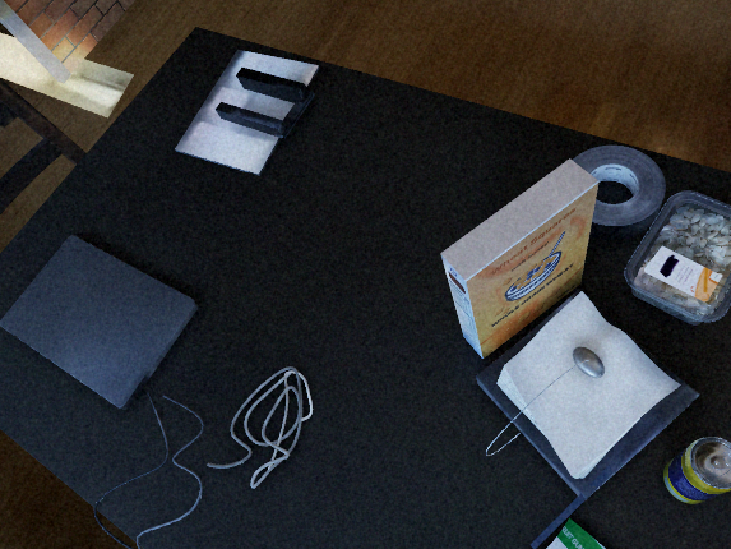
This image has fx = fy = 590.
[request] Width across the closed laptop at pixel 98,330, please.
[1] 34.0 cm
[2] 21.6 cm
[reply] 2
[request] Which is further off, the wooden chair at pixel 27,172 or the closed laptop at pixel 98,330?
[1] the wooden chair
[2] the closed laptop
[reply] 1
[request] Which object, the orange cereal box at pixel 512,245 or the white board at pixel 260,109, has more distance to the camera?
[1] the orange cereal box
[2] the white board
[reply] 2
